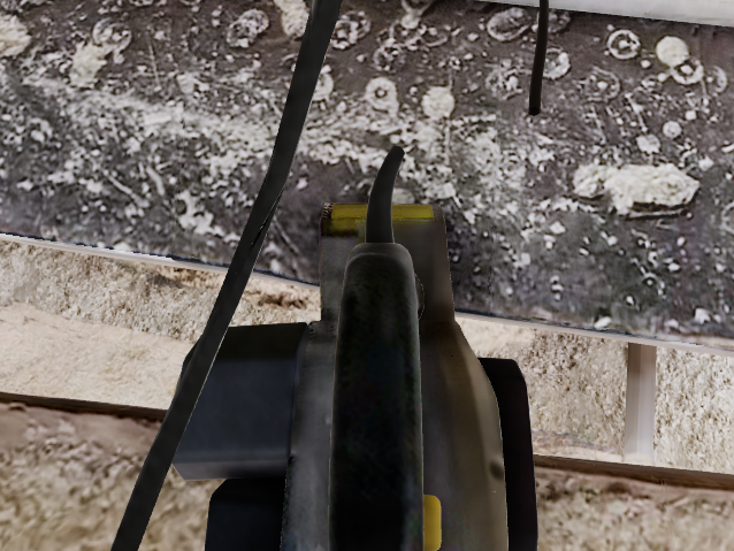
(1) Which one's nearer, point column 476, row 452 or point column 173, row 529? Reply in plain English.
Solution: Looks like point column 476, row 452.
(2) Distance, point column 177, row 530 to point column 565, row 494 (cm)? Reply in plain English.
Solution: 24.4 centimeters or so.
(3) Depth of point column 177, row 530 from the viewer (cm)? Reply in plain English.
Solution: Estimated at 27.0 centimeters.
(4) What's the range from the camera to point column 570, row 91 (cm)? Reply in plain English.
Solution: That's 30.8 centimeters.
